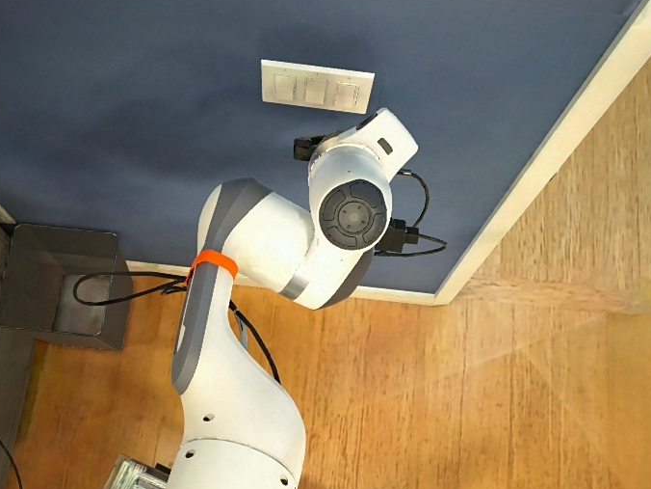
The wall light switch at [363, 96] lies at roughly 116.7 centimetres from the camera.
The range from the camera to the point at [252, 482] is 63.8 centimetres.
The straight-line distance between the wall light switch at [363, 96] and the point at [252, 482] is 68.1 centimetres.
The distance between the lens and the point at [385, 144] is 89.2 centimetres.
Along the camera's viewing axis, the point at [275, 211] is 81.9 centimetres out.
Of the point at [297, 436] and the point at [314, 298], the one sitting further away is the point at [314, 298].
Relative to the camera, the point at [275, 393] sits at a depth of 70.0 centimetres.
